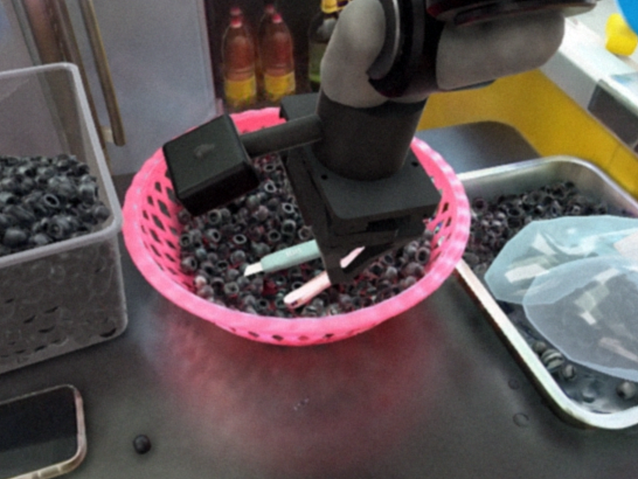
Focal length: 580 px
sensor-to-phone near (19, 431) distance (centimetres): 45
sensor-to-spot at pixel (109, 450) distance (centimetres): 46
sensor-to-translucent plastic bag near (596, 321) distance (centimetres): 49
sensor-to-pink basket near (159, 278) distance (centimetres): 45
